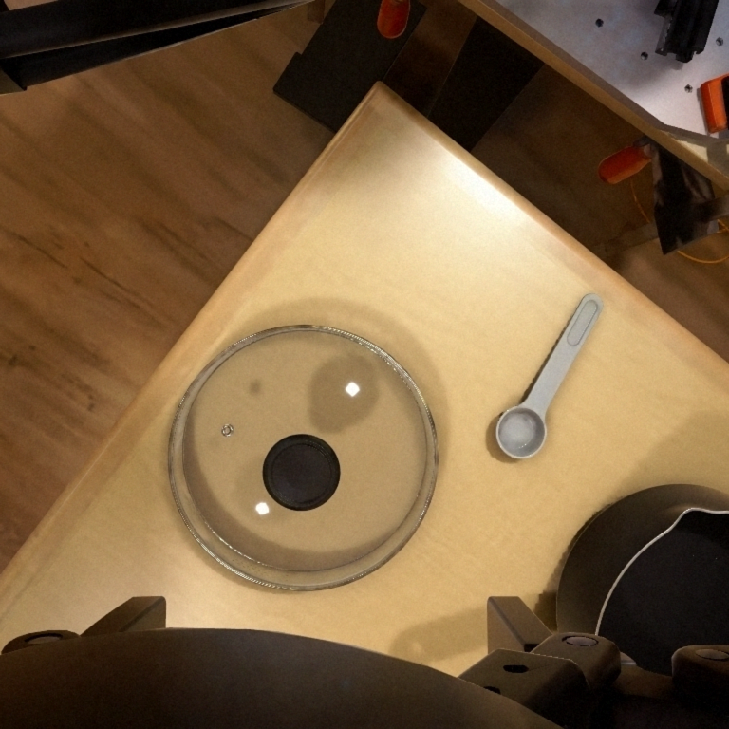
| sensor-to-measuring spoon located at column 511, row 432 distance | 0.569m |
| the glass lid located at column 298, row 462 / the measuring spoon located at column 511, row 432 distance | 0.187m |
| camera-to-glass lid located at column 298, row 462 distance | 0.483m |
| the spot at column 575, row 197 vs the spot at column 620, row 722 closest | The spot at column 620, row 722 |
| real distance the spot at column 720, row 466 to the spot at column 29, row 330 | 1.175m |
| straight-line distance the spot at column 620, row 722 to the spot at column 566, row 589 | 0.487m |
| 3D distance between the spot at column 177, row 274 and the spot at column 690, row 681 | 1.289m |
